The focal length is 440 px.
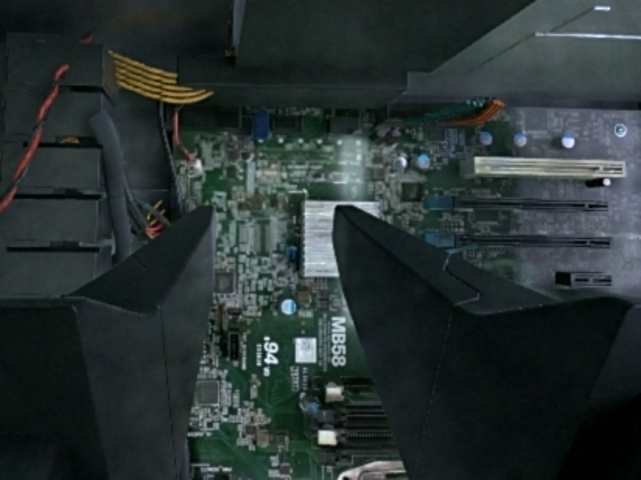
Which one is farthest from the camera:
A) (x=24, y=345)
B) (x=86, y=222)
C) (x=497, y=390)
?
(x=86, y=222)

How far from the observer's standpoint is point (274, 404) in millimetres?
252

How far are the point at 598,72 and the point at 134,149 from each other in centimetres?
24.5

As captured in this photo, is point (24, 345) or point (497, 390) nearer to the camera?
point (24, 345)

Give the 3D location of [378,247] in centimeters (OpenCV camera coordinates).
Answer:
(0.9, 0.1, 8.5)

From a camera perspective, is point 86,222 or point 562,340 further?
point 86,222

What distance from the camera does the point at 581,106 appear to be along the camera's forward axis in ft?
1.001

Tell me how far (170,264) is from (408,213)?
0.210 m

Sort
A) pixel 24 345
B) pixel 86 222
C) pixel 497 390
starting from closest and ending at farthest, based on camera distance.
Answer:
pixel 24 345 < pixel 497 390 < pixel 86 222

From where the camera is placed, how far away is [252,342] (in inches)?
9.74

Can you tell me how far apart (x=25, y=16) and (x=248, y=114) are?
0.121 m

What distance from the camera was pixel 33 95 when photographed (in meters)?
0.147

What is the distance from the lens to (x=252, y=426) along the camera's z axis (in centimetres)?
25.0

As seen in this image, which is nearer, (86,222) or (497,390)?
(497,390)

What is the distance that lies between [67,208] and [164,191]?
91 millimetres

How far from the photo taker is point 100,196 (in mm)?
155

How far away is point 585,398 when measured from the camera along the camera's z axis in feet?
0.155

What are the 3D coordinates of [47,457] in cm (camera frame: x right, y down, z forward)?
(-2.5, 2.0, 3.9)

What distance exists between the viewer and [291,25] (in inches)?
6.01

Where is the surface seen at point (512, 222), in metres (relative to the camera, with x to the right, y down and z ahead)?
(0.104, -0.013, 0.283)

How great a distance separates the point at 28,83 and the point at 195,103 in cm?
8.6

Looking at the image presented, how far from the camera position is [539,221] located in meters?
0.287
